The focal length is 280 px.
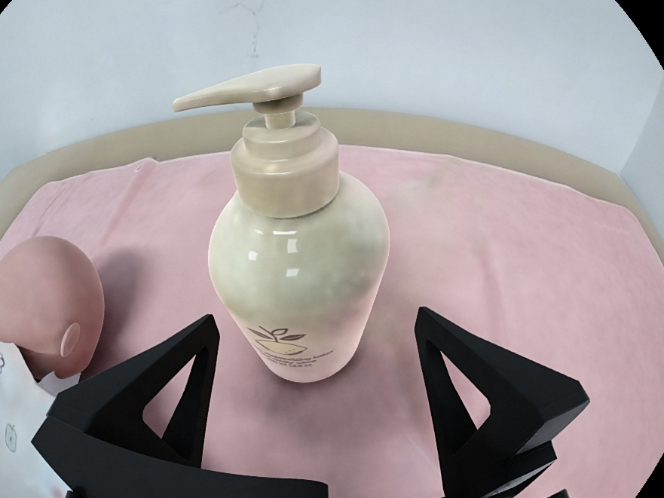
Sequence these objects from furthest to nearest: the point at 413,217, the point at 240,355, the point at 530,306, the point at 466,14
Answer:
the point at 466,14 → the point at 413,217 → the point at 530,306 → the point at 240,355

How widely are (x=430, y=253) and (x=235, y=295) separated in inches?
7.88

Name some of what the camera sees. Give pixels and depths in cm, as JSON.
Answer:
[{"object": "cream pump bottle", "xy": [276, 291], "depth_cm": 8.1}]

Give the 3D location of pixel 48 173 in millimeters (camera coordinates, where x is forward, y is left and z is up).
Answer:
(396, 686, 199)

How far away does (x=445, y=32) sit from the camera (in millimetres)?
328

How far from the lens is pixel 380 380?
0.171 m

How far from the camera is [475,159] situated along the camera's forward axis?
14.23 inches

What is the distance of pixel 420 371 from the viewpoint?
0.574 ft

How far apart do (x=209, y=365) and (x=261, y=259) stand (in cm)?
5.7

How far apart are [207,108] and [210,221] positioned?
35.4 cm

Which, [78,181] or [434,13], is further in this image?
[78,181]

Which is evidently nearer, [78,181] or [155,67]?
[78,181]

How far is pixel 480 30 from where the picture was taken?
12.19 inches

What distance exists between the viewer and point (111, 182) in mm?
334

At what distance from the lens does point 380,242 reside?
9.6 centimetres

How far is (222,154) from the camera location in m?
0.355

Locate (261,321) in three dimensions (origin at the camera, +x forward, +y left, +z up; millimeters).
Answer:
(88, 24, -24)

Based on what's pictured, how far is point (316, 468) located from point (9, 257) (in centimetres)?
25.4
